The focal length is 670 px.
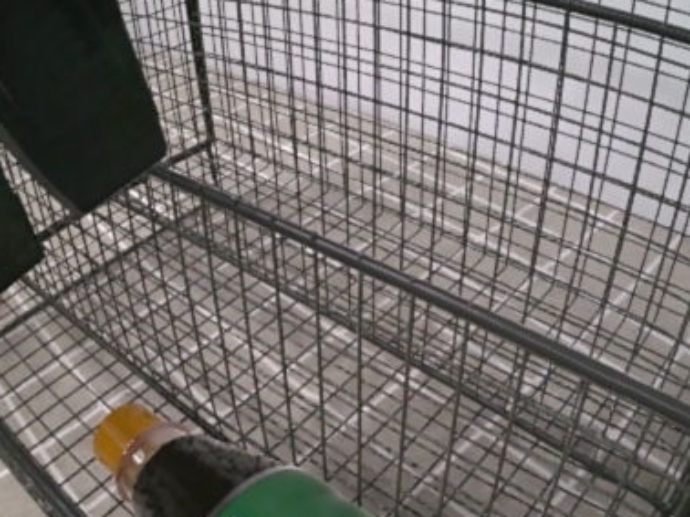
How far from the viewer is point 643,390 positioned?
0.103 metres

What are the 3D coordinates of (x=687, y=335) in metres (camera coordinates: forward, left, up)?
(0.332, -0.186, -0.038)

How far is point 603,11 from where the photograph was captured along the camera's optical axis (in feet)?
0.485

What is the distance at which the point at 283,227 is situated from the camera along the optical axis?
0.490 feet

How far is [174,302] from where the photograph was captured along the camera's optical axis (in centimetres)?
37.6

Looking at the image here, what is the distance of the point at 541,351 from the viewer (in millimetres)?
114

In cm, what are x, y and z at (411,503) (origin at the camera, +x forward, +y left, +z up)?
(26.1, -2.7, -10.0)

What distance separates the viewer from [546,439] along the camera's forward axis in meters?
0.226

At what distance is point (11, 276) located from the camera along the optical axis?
195 millimetres

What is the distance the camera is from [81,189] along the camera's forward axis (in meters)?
0.108

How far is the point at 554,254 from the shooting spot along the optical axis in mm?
394
